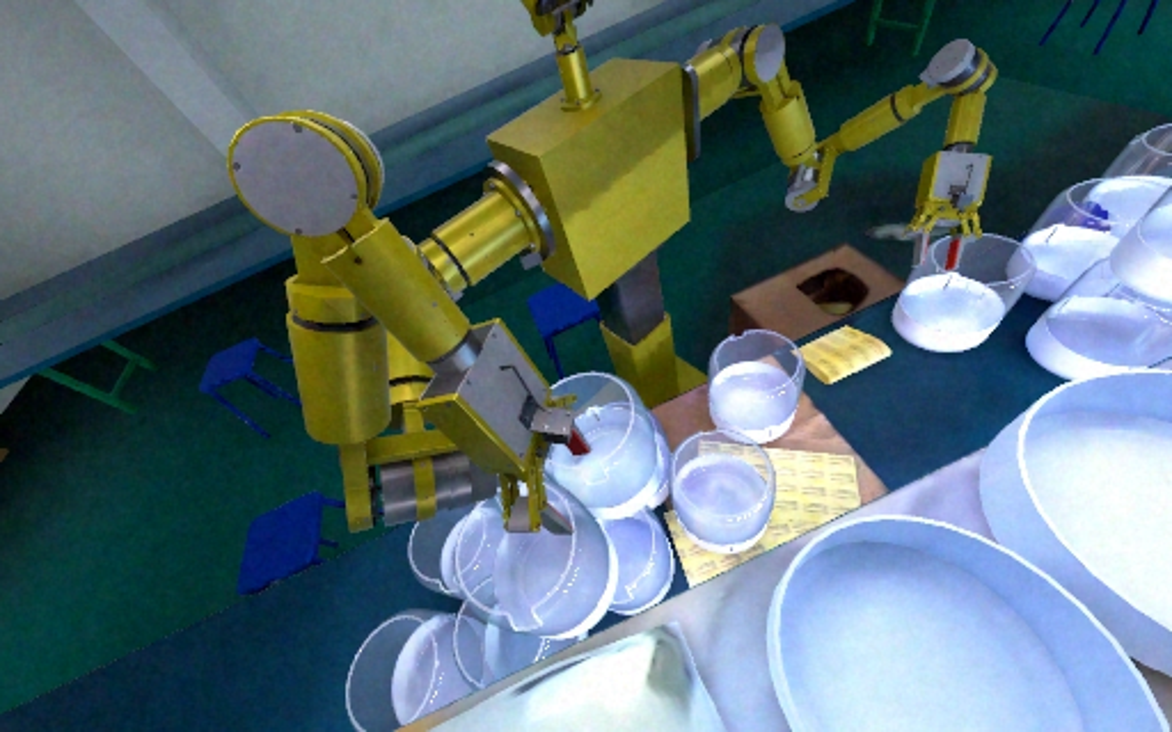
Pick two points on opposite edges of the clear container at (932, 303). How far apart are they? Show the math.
Actual size ≈ 18.2 cm
Edges: (922, 263), (1002, 318)
Size in the image = √((1002 - 922)² + (318 - 263)²) = 97 px
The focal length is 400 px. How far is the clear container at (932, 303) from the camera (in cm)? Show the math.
Distance = focal length × actual size / size in the image = 400 × 18.2 / 97 = 75.1 cm
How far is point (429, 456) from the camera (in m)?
0.407
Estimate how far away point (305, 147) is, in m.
0.214
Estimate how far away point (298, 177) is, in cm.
21.9
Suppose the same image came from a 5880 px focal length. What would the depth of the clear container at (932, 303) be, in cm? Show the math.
Distance = focal length × actual size / size in the image = 5880 × 18.2 / 97 = 1103.3 cm
